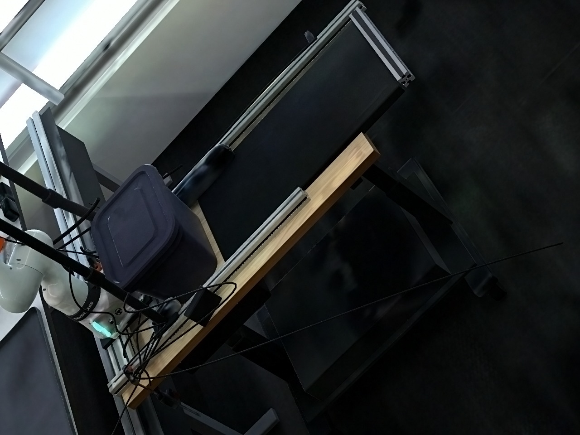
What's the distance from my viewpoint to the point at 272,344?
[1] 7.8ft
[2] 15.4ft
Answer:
[2]
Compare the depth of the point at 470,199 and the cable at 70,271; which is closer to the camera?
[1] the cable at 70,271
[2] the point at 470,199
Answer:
[1]
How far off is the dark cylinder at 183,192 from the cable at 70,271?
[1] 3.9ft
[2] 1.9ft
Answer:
[2]
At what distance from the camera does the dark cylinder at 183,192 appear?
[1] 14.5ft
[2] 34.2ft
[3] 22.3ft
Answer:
[1]
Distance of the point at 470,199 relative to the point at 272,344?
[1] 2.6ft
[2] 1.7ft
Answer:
[1]
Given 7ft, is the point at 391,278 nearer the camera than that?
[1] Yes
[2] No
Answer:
[2]
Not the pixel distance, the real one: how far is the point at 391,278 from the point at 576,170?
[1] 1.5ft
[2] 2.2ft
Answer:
[2]
